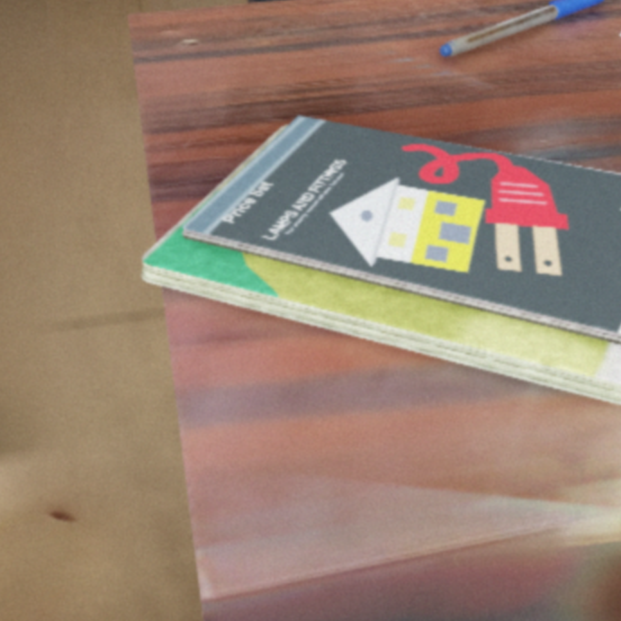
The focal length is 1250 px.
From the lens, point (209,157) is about 703 millimeters away.
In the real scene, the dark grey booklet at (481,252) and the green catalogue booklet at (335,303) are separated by 73 millimeters, point to point.
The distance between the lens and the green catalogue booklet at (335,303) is 555 millimeters.
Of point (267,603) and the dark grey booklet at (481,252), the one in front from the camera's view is point (267,603).
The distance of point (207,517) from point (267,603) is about 50 millimeters.
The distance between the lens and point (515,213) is 604 millimeters.
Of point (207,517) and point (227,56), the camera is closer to point (207,517).
